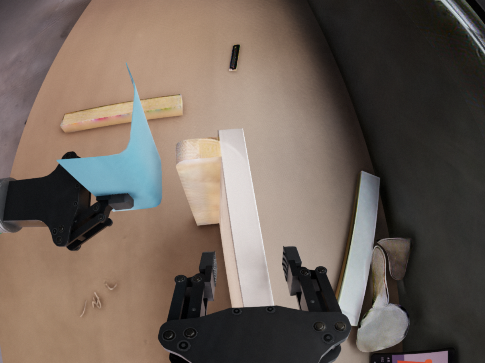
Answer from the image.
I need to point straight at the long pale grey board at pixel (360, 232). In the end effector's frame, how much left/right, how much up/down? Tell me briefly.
Move 20.5 centimetres right and 13.8 centimetres down.
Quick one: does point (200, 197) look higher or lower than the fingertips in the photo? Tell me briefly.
Point (200, 197) is higher in the photo.
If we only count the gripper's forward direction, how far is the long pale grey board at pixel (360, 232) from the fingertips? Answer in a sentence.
Counting only the direction the gripper points, the long pale grey board at pixel (360, 232) is ahead of the jaw tips by 20.2 centimetres.
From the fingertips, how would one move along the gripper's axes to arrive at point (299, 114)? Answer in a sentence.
The fingertips will meet point (299, 114) after a gripper-frame move of 12.3 centimetres right, 3.5 centimetres up and 39.5 centimetres forward.
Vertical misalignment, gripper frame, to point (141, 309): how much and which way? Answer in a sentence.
To bring the jaws onto point (141, 309) vertically in the wrist view, the gripper should travel 21.2 centimetres down.
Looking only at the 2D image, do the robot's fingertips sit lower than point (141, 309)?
No.
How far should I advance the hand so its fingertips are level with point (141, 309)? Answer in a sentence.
Looking down the gripper's axis, the fingertips are behind point (141, 309) by 10.7 centimetres.
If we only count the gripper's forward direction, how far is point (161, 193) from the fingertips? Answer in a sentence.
Depth-wise, along the approach, point (161, 193) lies in front of the fingers by 9.2 centimetres.
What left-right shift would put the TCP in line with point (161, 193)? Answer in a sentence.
The side offset from the fingertips to point (161, 193) works out to 8.5 centimetres left.
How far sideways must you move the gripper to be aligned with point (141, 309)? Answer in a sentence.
The side offset from the fingertips to point (141, 309) works out to 16.9 centimetres left.
